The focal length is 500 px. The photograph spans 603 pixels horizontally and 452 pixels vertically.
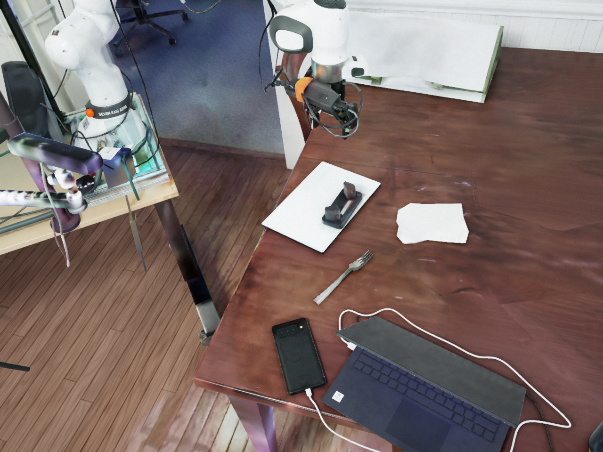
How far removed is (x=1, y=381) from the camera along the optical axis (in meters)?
1.967

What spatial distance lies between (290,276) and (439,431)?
486mm

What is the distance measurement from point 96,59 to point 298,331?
0.898m

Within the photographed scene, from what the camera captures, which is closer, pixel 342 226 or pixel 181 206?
pixel 342 226

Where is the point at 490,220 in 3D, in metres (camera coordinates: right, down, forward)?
(0.489, -0.015, 1.299)

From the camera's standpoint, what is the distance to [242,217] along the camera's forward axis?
2468 mm

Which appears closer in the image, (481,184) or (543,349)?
(543,349)

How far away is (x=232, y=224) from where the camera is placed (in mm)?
2439

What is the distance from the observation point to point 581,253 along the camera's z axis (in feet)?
3.940

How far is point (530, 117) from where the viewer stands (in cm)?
157.4

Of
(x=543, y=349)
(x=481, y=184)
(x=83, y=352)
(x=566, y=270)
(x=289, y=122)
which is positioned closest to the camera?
(x=543, y=349)

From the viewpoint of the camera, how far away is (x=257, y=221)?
244.2 cm

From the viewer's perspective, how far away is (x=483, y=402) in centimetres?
82.0

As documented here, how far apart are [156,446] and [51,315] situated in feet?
2.663

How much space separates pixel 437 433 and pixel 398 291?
33.6 cm

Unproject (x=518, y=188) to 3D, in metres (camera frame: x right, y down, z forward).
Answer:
(0.592, -0.103, 1.368)

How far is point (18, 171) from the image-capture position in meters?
1.584
